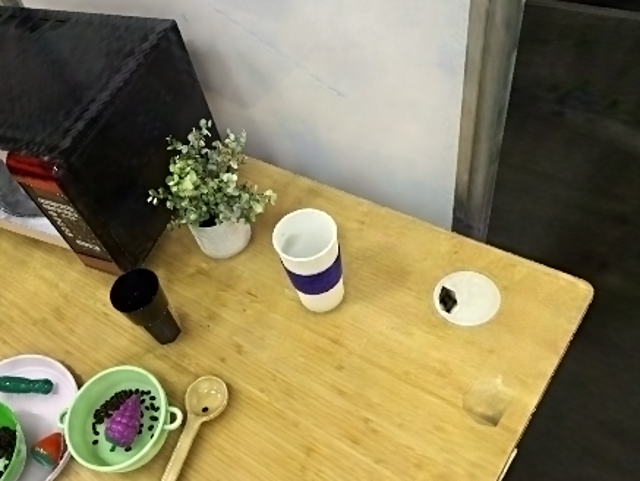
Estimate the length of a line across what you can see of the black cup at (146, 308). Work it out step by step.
Physical size ~ 7.0 cm
Edges: (132, 323), (165, 290)
Size in the image = sqrt((165 - 132)**2 + (323 - 290)**2) = 47 px
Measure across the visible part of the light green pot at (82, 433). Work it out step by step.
Physical size ~ 15.4 cm
Edges: (77, 461), (158, 381)
Size in the image = sqrt((158 - 77)**2 + (461 - 381)**2) = 114 px
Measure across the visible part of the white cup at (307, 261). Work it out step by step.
Physical size ~ 8.3 cm
Edges: (285, 272), (339, 248)
Size in the image = sqrt((339 - 285)**2 + (272 - 248)**2) = 59 px
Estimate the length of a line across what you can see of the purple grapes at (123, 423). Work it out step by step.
Physical size ~ 8.8 cm
Edges: (112, 451), (136, 394)
Size in the image = sqrt((136 - 112)**2 + (451 - 394)**2) = 62 px
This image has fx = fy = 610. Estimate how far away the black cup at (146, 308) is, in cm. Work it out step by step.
Distance = focal length * physical size / size in the image = 610 * 7.0 / 47 = 90.9 cm
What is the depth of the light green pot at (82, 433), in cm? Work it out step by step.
Distance = focal length * physical size / size in the image = 610 * 15.4 / 114 = 82.4 cm
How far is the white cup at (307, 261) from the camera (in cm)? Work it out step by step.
Distance = focal length * physical size / size in the image = 610 * 8.3 / 59 = 85.8 cm
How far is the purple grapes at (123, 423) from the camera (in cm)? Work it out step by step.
Distance = focal length * physical size / size in the image = 610 * 8.8 / 62 = 86.6 cm
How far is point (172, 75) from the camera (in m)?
0.99
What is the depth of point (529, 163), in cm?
197.9
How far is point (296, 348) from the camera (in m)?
0.91
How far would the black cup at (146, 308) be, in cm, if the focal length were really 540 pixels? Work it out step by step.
Distance = focal length * physical size / size in the image = 540 * 7.0 / 47 = 80.4 cm
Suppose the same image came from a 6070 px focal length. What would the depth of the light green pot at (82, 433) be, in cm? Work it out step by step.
Distance = focal length * physical size / size in the image = 6070 * 15.4 / 114 = 820.0 cm
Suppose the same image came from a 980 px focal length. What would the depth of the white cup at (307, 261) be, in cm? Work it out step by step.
Distance = focal length * physical size / size in the image = 980 * 8.3 / 59 = 137.9 cm
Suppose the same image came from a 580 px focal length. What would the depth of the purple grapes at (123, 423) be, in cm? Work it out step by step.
Distance = focal length * physical size / size in the image = 580 * 8.8 / 62 = 82.3 cm
